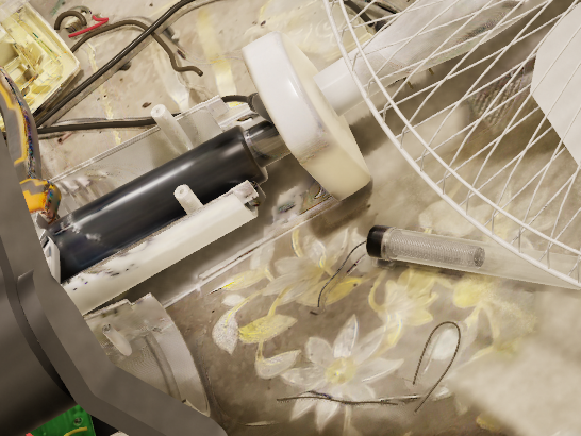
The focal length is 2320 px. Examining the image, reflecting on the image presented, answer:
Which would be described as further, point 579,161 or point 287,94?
point 287,94

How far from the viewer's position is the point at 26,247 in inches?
25.10

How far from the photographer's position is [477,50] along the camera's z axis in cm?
118.3

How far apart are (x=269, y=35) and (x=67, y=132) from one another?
193mm

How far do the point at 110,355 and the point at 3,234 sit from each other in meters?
0.540

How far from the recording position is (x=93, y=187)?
1208mm

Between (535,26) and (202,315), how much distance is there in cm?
22.4

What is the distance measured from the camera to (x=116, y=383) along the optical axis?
2.034ft

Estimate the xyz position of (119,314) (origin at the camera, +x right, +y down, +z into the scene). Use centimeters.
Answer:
(-8.4, 4.8, 114.4)

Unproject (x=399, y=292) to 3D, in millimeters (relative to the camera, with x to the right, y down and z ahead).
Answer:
(53, 36, 1121)

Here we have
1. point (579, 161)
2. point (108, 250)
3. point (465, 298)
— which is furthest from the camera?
point (108, 250)

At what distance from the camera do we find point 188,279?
3.889 feet

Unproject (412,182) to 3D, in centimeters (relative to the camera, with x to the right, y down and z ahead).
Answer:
(6.1, -1.8, 115.5)

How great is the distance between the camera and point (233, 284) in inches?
46.08

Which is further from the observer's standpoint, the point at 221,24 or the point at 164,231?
the point at 221,24

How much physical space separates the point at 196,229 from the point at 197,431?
53.8 cm

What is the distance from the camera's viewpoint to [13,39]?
4.323 ft

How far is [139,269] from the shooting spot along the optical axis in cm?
116.3

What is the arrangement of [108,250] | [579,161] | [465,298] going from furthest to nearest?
1. [108,250]
2. [465,298]
3. [579,161]

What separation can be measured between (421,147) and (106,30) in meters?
0.236

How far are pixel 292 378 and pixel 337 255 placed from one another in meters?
0.069

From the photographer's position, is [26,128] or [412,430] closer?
[412,430]

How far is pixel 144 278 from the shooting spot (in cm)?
117.5
